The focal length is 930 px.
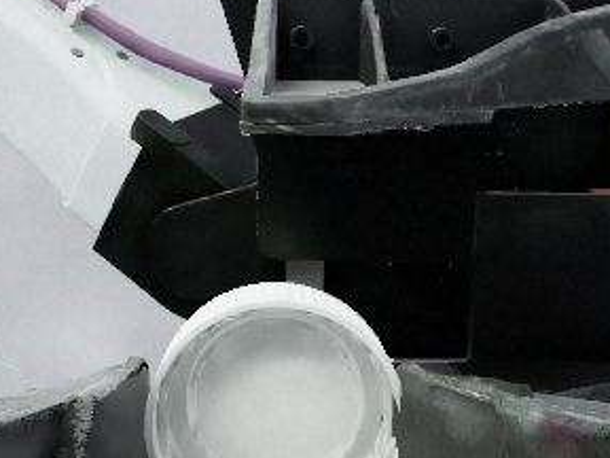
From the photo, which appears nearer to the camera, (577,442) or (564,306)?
(577,442)

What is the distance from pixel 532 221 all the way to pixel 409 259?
1.15 inches

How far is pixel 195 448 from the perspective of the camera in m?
0.122

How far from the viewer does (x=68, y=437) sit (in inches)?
2.75

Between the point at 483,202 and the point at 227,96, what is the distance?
0.566 feet

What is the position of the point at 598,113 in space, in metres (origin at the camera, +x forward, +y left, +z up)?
(0.233, -0.072, 0.028)

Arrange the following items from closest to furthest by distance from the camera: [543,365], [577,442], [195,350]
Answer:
[577,442] < [195,350] < [543,365]

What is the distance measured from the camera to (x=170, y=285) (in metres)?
0.327

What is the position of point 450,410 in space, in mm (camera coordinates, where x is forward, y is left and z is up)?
(90, -14, -17)

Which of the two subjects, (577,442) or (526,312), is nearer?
(577,442)

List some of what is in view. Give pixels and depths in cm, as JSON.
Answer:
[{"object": "white bottle cap", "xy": [289, 410], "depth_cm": 12.2}]

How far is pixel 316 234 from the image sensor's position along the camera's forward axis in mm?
217

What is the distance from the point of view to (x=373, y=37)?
181 millimetres

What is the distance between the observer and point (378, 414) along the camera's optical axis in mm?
123

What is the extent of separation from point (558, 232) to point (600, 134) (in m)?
0.032

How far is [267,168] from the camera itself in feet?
0.705

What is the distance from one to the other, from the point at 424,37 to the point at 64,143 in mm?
178

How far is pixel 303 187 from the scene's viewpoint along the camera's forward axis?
216 mm
